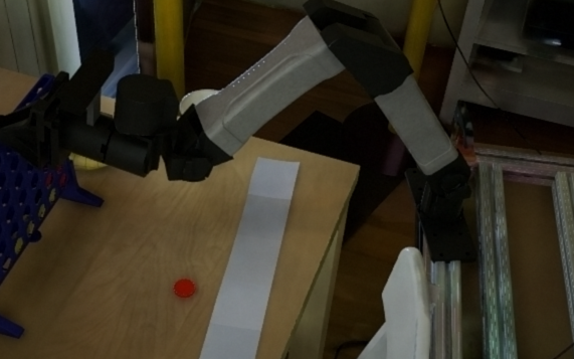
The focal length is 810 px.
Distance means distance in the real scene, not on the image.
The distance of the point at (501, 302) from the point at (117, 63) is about 6.3 feet.
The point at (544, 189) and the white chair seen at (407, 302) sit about 1.6 feet from each other.
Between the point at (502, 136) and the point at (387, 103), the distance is 5.6 feet.
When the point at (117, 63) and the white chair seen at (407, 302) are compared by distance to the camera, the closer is the white chair seen at (407, 302).
